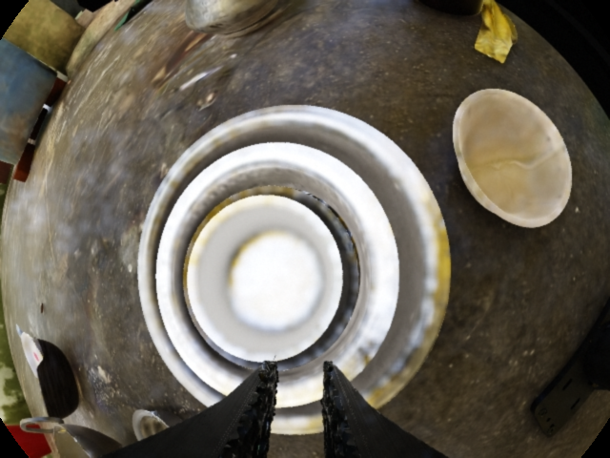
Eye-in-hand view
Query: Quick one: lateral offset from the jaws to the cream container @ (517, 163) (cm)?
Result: right by 19.5 cm
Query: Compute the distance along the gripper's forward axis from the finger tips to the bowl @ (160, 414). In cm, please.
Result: 7.7 cm
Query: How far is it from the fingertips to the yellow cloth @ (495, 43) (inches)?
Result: 15.2 in
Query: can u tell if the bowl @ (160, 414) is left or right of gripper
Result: left
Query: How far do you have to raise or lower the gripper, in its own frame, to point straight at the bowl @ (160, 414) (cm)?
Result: down by 18.5 cm
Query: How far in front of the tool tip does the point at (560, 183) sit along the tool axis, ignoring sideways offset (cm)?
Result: 5.8 cm
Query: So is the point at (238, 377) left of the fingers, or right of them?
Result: left
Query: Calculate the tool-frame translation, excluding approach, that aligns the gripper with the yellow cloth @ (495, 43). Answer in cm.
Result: right by 23.7 cm, up by 26.4 cm
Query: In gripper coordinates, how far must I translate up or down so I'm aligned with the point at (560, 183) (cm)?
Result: up by 8.4 cm
